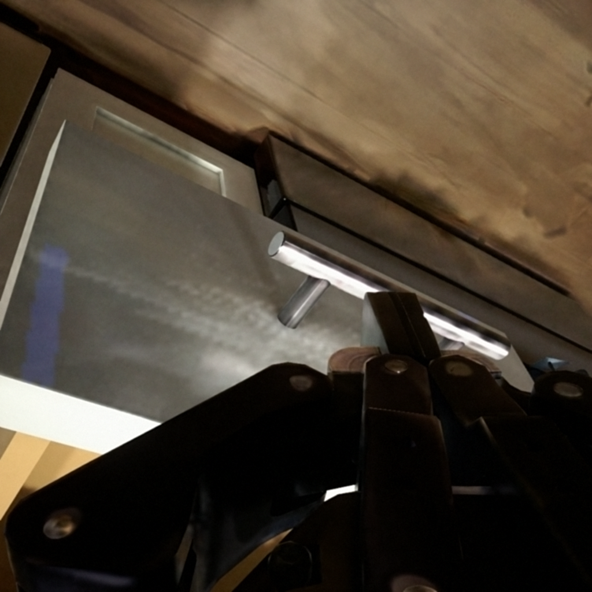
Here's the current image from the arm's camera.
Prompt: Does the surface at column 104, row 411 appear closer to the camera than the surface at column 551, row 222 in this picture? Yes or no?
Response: yes

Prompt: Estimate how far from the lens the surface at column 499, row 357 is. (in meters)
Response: 0.309

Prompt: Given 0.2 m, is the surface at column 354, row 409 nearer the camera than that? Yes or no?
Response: yes

